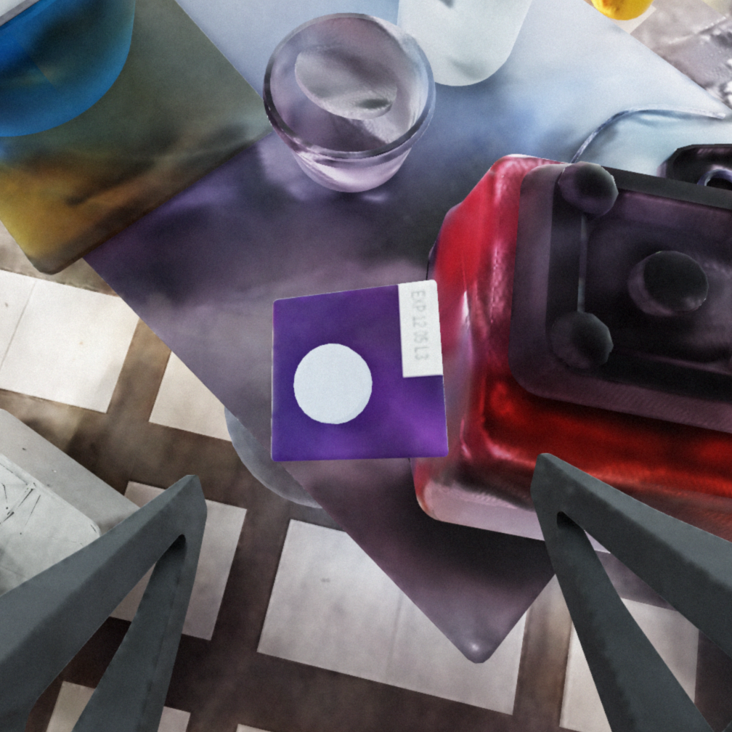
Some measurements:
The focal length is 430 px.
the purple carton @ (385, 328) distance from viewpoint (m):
0.182
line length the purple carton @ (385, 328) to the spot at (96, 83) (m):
0.410
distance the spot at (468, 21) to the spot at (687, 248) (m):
0.291
